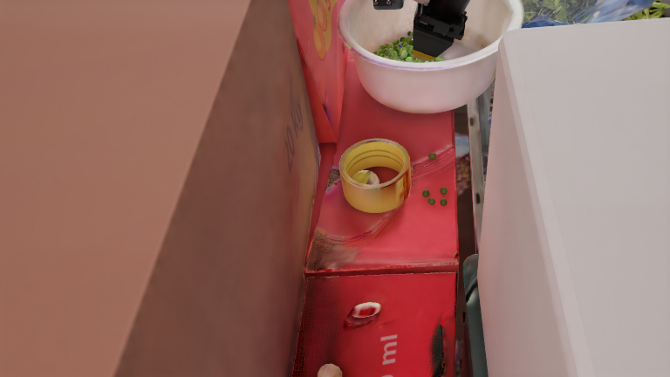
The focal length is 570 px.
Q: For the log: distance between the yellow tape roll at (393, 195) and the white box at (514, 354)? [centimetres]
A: 35.9 centimeters
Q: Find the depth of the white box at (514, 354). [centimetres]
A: 36.6 centimeters
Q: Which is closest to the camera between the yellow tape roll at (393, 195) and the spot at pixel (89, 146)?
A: The spot at pixel (89, 146)
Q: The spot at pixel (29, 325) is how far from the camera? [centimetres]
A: 29.8 centimeters
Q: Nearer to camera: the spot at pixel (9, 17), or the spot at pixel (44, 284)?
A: The spot at pixel (44, 284)
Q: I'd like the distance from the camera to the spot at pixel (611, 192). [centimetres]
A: 27.8 centimeters
